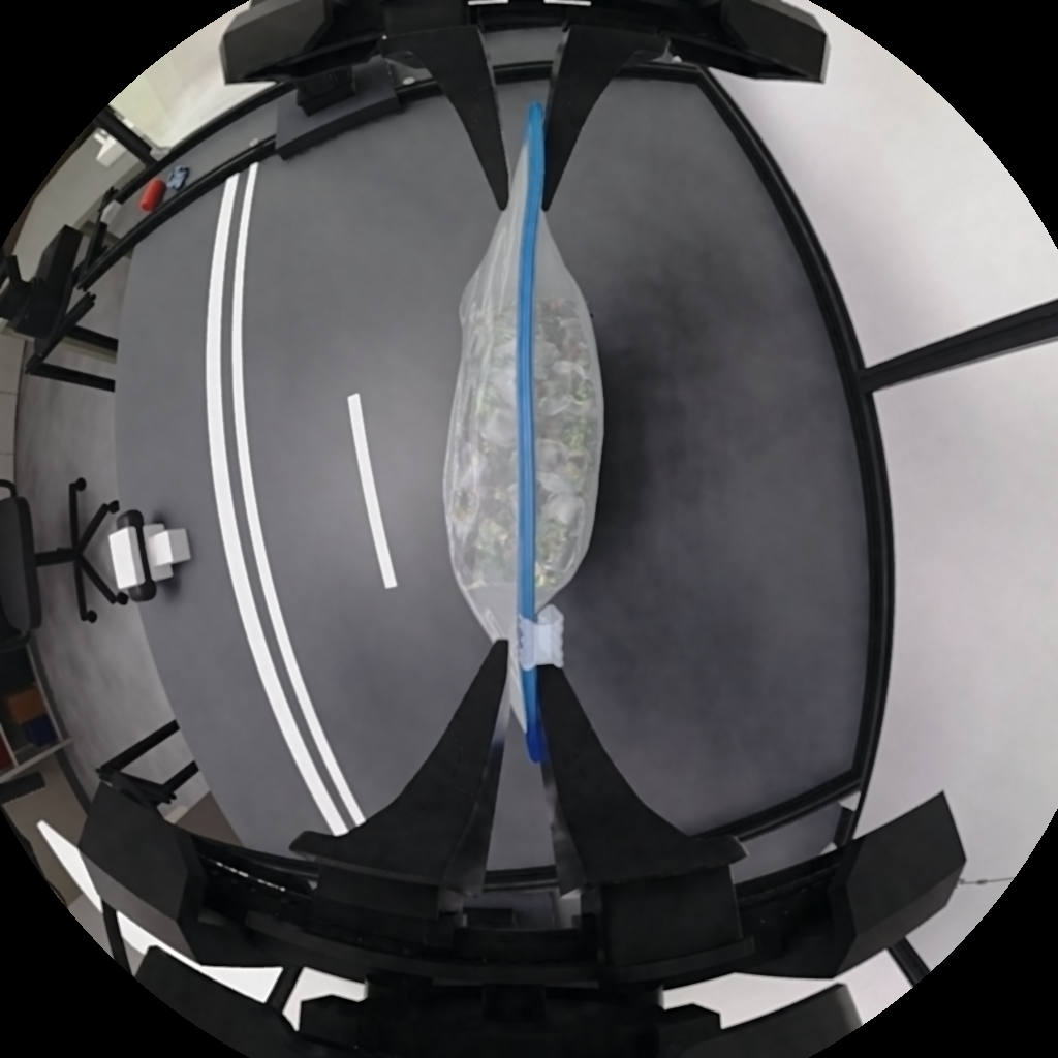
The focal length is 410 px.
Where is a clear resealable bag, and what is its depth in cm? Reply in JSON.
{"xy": [538, 344], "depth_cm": 11.3}
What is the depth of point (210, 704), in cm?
30.8
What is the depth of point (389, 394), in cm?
28.5
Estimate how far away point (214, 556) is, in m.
0.30
